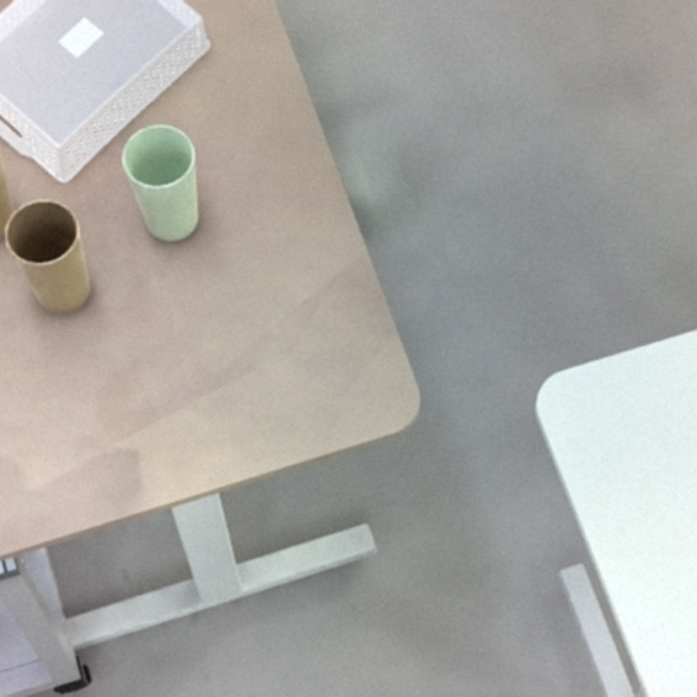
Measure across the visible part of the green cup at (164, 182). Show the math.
Real size ≈ 8.0 cm
Endpoints: (130, 185), (195, 180)
Apparent size = √((195 - 130)² + (185 - 180)²) = 65 px
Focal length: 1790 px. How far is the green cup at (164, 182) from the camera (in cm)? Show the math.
Depth = focal length × real size / apparent size = 1790 × 8.0 / 65 = 220.3 cm
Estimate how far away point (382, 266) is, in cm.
328.2
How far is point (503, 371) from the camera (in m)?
3.20
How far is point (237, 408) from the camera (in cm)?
219.4
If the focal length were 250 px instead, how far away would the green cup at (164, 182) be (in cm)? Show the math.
Depth = focal length × real size / apparent size = 250 × 8.0 / 65 = 30.8 cm
